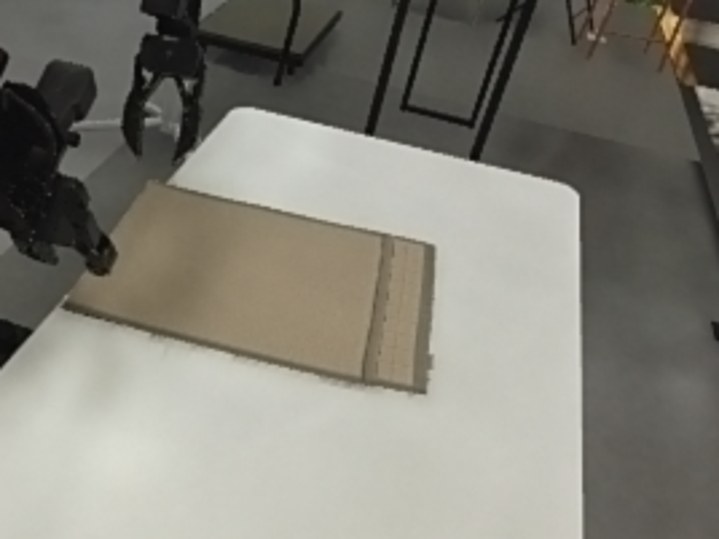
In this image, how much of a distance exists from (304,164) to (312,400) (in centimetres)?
55.3

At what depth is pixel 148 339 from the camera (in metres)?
0.893

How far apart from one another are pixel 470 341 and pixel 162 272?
1.268 feet

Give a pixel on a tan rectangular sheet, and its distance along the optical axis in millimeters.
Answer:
[379,280], 1084 millimeters

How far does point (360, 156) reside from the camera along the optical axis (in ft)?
4.563

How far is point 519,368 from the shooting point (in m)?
0.997

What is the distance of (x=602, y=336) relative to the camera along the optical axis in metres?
2.584

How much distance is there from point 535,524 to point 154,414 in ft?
1.255

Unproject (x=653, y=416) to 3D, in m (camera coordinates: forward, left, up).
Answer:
(2.312, -0.758, -0.398)

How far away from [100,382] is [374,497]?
0.304 metres

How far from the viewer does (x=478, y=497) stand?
0.810m

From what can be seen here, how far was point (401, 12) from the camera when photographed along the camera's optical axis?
90.30 inches

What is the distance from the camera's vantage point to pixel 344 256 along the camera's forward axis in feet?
3.658

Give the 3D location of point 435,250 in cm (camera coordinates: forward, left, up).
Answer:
(117.5, -10.0, 2.3)

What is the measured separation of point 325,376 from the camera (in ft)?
2.979
